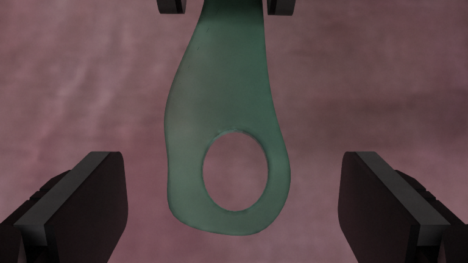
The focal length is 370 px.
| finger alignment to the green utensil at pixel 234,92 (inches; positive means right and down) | [0, -1] |
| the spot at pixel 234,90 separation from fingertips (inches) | 1 |
